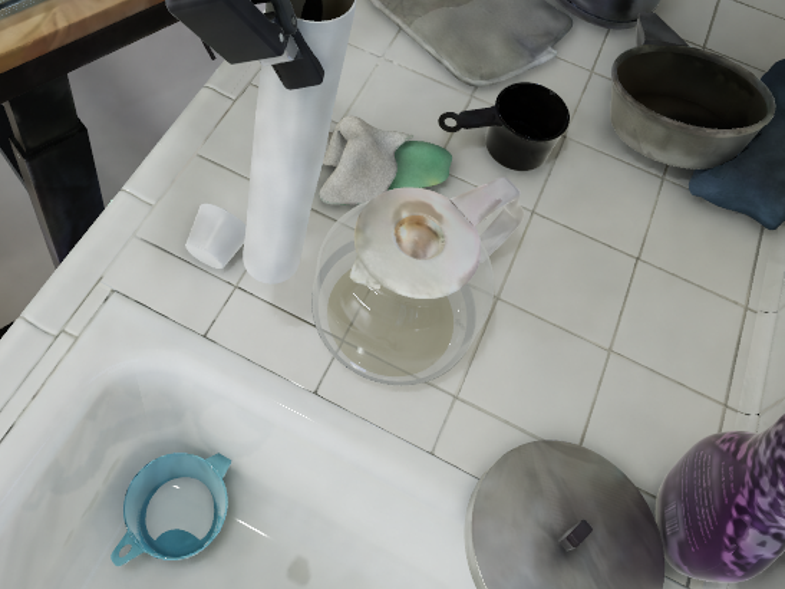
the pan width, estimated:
157 millimeters
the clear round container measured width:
145 millimeters
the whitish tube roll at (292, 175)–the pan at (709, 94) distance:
638 millimeters
